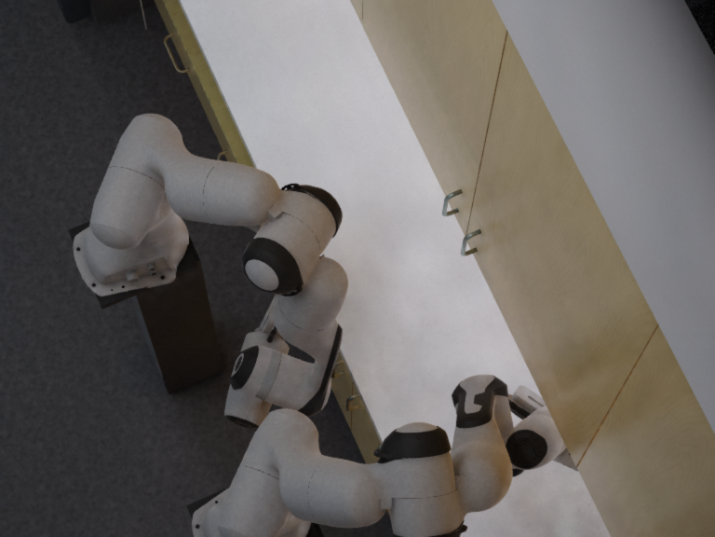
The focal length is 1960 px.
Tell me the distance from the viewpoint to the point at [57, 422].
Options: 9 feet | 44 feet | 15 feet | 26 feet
15 feet
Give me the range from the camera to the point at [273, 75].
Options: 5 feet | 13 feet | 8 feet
13 feet
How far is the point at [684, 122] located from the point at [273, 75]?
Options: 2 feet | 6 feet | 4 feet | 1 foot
6 feet
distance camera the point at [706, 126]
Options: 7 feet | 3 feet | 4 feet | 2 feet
7 feet
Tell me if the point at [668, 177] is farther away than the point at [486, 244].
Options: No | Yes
No
